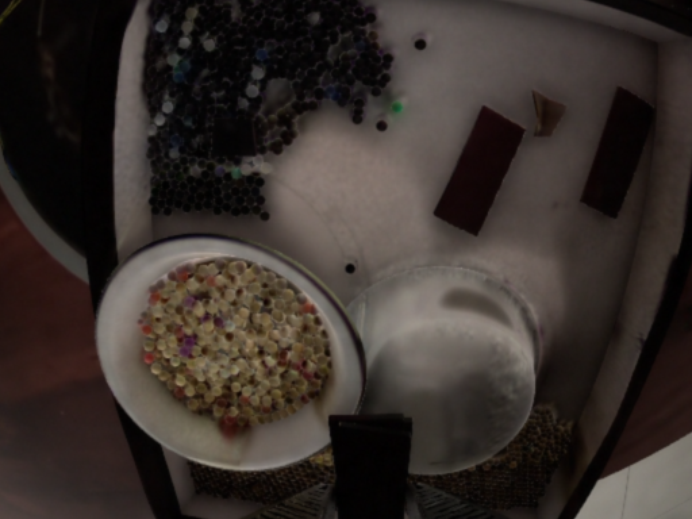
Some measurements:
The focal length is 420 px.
viewer distance to the dark brown strip located at [472, 166] = 16.4 centimetres
range the spot at [138, 377] to the shallow rectangular tray located at [381, 196] = 13.5 centimetres
straight-line distance the white bowl located at [120, 343] to the dark brown strip located at [472, 166] = 16.6 centimetres
the spot at [503, 454] observed depth = 21.6 centimetres
the dark rectangular block located at [376, 498] z distance from camera = 12.7 centimetres
the shallow rectangular tray located at [381, 196] depth from viewpoint = 17.2 centimetres
lens-to-spot at [172, 172] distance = 16.8 centimetres
sensor-to-small brown flake located at [548, 119] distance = 15.5 centimetres
